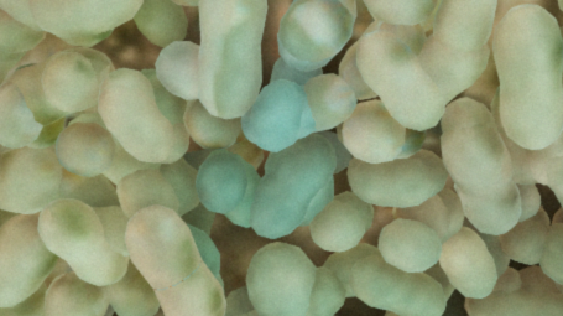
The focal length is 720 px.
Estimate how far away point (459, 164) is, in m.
0.154
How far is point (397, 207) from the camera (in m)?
0.169
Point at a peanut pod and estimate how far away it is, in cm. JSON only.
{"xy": [152, 254], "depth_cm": 14.6}
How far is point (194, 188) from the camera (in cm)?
16.2
